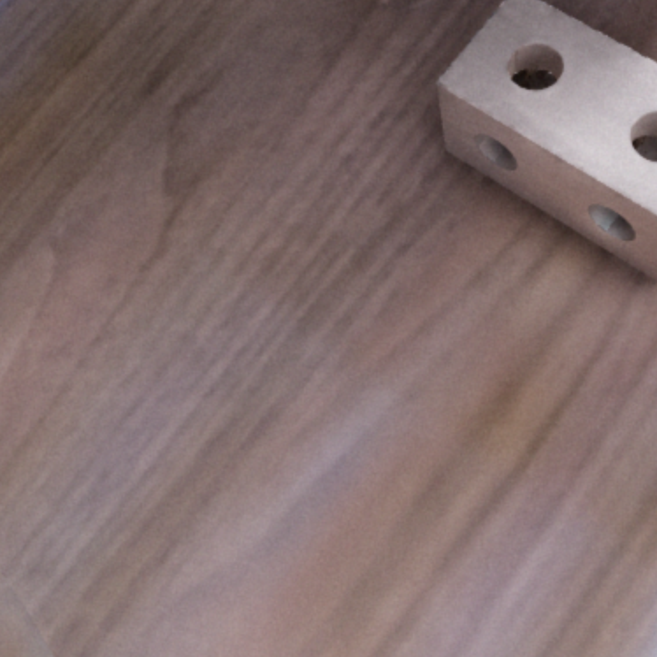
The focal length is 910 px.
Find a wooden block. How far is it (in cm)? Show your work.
Position in the image: (591, 164)
Edges: (539, 208), (636, 52)
Span in pixels = √((636 − 539)² + (208 − 52)²) = 184 px
Actual span ≈ 4.0 cm
Distance from the camera = focal length × actual span ÷ span in pixels = 910 × 4.0 ÷ 184 = 19.8 cm
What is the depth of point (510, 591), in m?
0.183
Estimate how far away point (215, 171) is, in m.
0.226
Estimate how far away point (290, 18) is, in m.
0.240
